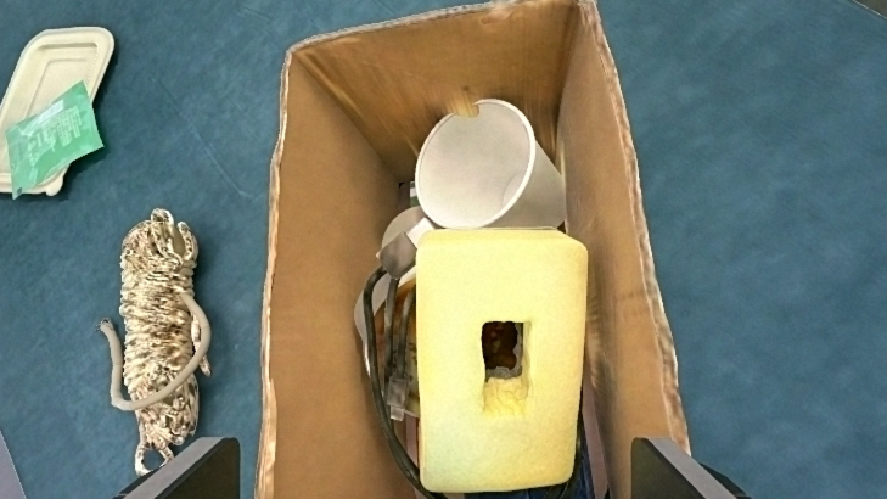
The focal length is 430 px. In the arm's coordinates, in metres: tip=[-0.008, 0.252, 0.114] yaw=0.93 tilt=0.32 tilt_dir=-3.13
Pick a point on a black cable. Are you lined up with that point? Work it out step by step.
Black cable: pixel (398, 250)
Where the gripper would land: (483, 413)
Gap right in the picture ≈ -0.037 m
Gap up in the picture ≈ 0.071 m
Picture right, in the arm's axes = (cos(yaw), sin(yaw)) = (cos(0.93), sin(0.93)) = (0.598, 0.802)
Picture up, in the arm's axes = (-sin(yaw), cos(yaw)) = (-0.802, 0.598)
Move = gap right · picture right + gap up · picture up = -0.037 · (0.598, 0.802) + 0.071 · (-0.802, 0.598) = (-0.079, 0.013) m
New position = tip + move = (-0.008, 0.252) + (-0.079, 0.013) = (-0.087, 0.265) m
Distance to move = √((-0.079)² + 0.013²) = 0.080 m
Lined up (within 0.02 m)? 0.080 ≥ 0.02, so no
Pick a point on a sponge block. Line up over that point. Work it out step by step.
Sponge block: pixel (478, 443)
Where the gripper would land: (483, 413)
Gap right in the picture ≈ -0.002 m
Gap up in the picture ≈ -0.012 m
Picture right, in the arm's axes = (cos(yaw), sin(yaw)) = (cos(0.93), sin(0.93)) = (0.598, 0.802)
Picture up, in the arm's axes = (-sin(yaw), cos(yaw)) = (-0.802, 0.598)
Move = gap right · picture right + gap up · picture up = -0.002 · (0.598, 0.802) + (-0.012) · (-0.802, 0.598) = (0.008, -0.009) m
New position = tip + move = (-0.008, 0.252) + (0.008, -0.009) = (0.000, 0.243) m
Distance to move = √(0.008² + (-0.009)²) = 0.012 m
Lined up before moving (within 0.02 m)? 0.012 < 0.02, so yes
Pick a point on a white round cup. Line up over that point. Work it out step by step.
White round cup: pixel (487, 172)
Where the gripper would land: (483, 413)
Gap right in the picture ≈ -0.004 m
Gap up in the picture ≈ 0.141 m
Picture right, in the arm's axes = (cos(yaw), sin(yaw)) = (cos(0.93), sin(0.93)) = (0.598, 0.802)
Picture up, in the arm's axes = (-sin(yaw), cos(yaw)) = (-0.802, 0.598)
Move = gap right · picture right + gap up · picture up = -0.004 · (0.598, 0.802) + 0.141 · (-0.802, 0.598) = (-0.115, 0.081) m
New position = tip + move = (-0.008, 0.252) + (-0.115, 0.081) = (-0.123, 0.333) m
Distance to move = √((-0.115)² + 0.081²) = 0.141 m
Lined up before moving (within 0.02 m)? 0.141 ≥ 0.02, so no
